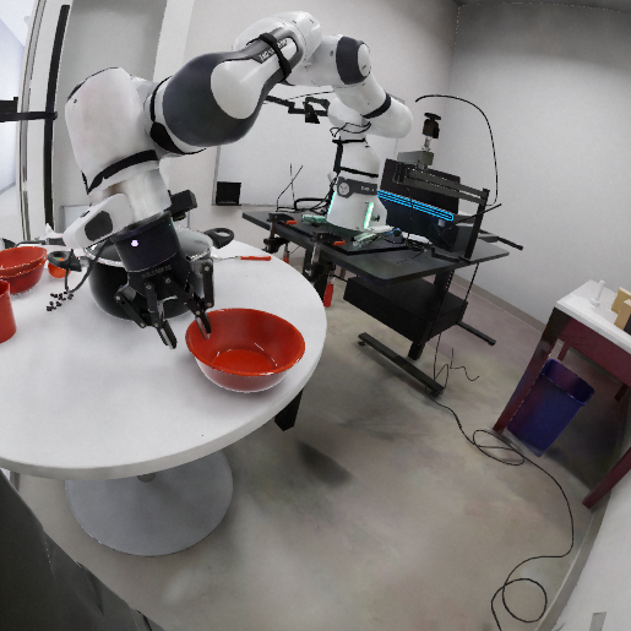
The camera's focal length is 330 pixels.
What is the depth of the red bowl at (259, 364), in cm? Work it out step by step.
True span ≈ 15.1 cm
Edge pixels: (188, 349), (304, 349)
Span in the image = 304 - 188 = 116 px
Depth = focal length × true span / span in the image = 330 × 15.1 / 116 = 43.0 cm
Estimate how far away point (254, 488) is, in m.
1.01
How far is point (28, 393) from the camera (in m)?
0.33
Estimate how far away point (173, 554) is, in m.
0.73
